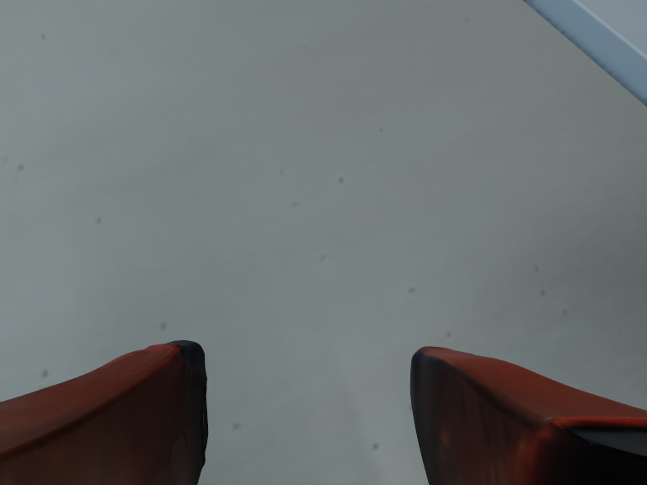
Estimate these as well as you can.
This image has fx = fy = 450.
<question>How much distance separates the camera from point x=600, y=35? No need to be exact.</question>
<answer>30 cm</answer>
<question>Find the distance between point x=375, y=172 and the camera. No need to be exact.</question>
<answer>24 cm</answer>
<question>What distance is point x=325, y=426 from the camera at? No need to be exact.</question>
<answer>18 cm</answer>
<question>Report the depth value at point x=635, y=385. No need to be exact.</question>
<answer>19 cm</answer>
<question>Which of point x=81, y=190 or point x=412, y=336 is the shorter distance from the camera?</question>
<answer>point x=412, y=336</answer>
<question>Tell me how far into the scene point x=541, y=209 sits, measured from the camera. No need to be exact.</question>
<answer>23 cm</answer>
